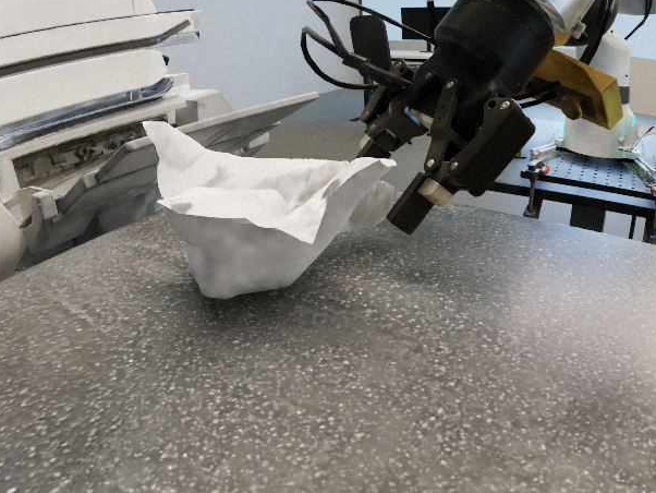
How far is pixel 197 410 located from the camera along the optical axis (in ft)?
0.702

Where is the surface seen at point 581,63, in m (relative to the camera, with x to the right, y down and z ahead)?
(0.184, -0.131, 0.311)

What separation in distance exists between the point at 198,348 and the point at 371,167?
0.431 ft

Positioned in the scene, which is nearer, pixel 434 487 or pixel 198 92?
pixel 434 487

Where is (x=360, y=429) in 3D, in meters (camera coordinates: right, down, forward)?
(0.014, 0.077, 0.201)

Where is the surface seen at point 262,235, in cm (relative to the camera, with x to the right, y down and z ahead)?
(-3.3, -0.6, 25.0)

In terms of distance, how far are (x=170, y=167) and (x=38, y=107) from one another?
48.1 cm

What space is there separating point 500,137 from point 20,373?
0.998 ft

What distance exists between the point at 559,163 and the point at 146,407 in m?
0.914

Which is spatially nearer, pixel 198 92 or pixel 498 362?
pixel 498 362

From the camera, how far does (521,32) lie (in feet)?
0.914

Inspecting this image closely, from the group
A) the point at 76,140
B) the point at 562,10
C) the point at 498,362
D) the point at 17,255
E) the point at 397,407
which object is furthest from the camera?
the point at 76,140

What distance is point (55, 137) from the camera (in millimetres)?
650

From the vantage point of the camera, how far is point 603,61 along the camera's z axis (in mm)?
783

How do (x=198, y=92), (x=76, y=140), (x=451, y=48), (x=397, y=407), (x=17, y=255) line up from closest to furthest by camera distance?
(x=397, y=407) → (x=451, y=48) → (x=17, y=255) → (x=76, y=140) → (x=198, y=92)

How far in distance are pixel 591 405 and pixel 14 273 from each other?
73.3 centimetres

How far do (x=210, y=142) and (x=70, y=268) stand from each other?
29.6 cm

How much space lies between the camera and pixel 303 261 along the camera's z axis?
0.284 metres

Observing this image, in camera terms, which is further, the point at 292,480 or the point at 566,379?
the point at 566,379

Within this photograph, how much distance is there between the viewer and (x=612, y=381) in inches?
8.24

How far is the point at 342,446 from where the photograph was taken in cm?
19.2

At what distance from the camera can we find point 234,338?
0.871 feet

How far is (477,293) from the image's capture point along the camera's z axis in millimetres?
293
